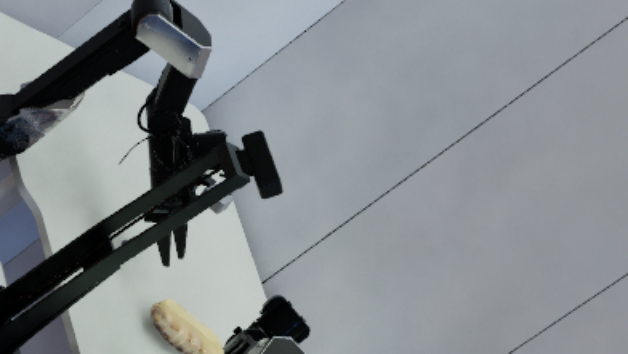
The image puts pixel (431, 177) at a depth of 3.71 m.
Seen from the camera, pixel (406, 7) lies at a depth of 3.87 m.
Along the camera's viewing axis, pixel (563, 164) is 3.55 m out.
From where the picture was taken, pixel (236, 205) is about 3.98 m away.
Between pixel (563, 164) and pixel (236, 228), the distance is 0.67 m.
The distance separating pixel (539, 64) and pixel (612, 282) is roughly 0.43 m.
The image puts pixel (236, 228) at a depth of 3.92 m.
